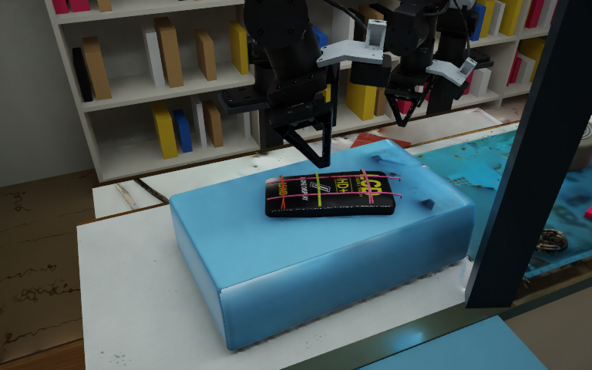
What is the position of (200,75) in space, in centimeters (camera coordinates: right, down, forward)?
(-40.5, -46.7, 202.1)

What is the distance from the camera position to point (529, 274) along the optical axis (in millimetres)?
620

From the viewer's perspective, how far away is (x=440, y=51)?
112.7cm

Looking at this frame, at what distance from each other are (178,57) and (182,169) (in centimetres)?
109.3

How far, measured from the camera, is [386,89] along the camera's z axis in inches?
33.73

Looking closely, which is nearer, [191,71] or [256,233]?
[256,233]

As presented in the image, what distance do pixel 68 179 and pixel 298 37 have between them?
198.7 cm

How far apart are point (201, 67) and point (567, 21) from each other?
5.926 ft

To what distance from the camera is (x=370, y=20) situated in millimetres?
520

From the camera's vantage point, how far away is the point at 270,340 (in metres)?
0.540

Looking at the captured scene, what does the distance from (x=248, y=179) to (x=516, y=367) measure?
382mm

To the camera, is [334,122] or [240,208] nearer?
[240,208]

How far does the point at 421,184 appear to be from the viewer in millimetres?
624

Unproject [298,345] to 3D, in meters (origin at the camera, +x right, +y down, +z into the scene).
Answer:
(0.003, 0.181, 0.534)

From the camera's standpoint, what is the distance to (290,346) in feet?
1.751

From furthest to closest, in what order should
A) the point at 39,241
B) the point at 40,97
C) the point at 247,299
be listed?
the point at 40,97
the point at 39,241
the point at 247,299

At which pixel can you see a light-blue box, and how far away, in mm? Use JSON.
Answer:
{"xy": [247, 264], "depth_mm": 508}

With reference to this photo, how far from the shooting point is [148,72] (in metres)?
2.048

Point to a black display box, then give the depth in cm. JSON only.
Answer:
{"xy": [377, 200], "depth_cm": 57.4}
